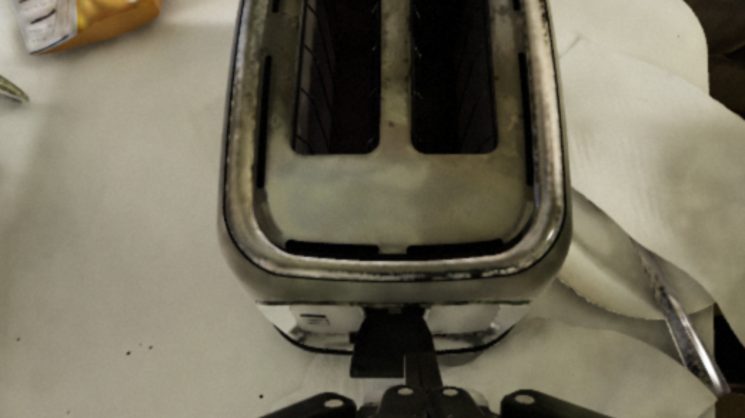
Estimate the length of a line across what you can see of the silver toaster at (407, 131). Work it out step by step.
Physical size ≈ 13.6 cm
Endpoints: (222, 131), (566, 131)
Size in the image = 566 - 222 = 344 px
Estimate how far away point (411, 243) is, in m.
0.176
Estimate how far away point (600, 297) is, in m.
0.331
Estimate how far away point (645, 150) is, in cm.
36.7
